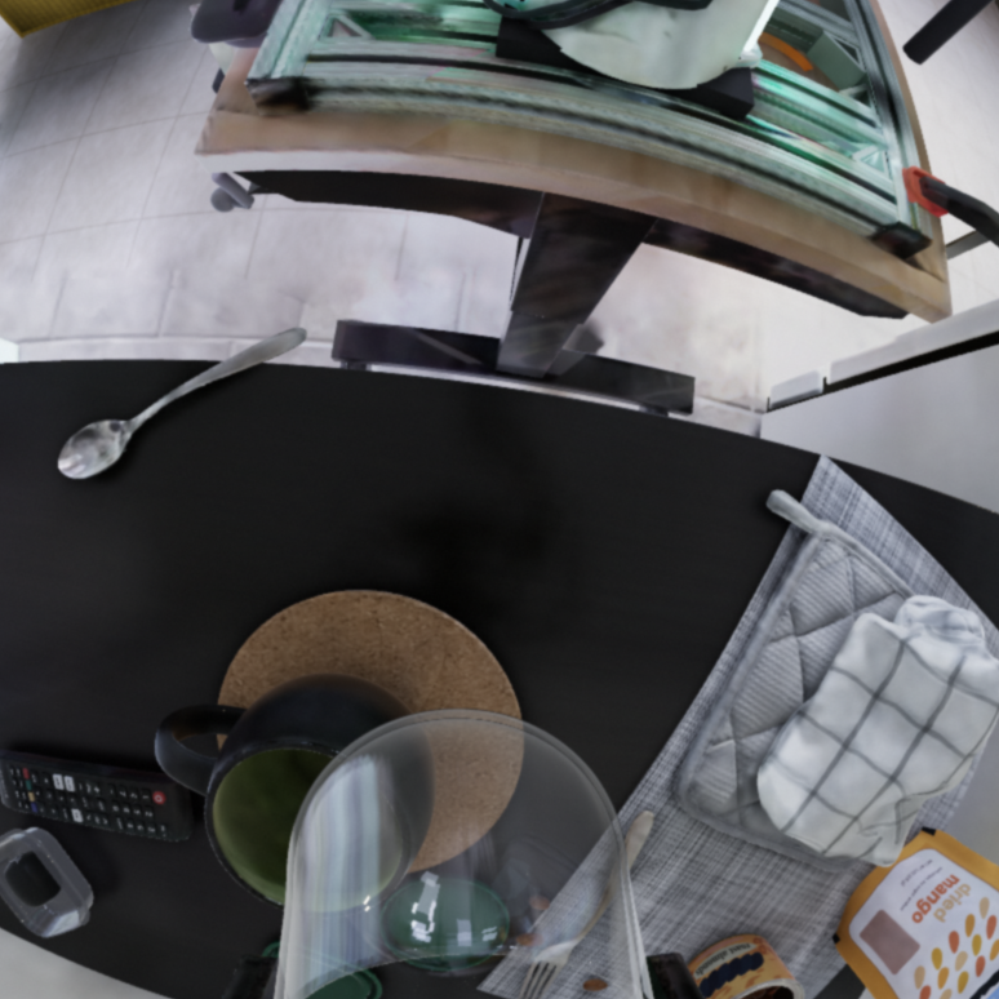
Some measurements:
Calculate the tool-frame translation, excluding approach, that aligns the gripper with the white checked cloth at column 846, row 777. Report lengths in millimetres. 240 millimetres to the right and 59 millimetres down
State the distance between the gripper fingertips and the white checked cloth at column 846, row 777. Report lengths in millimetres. 302 millimetres
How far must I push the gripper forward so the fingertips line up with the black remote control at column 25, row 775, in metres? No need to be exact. 0.20 metres
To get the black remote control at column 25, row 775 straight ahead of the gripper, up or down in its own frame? down
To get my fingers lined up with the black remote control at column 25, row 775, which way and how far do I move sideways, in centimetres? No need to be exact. 30 centimetres to the left
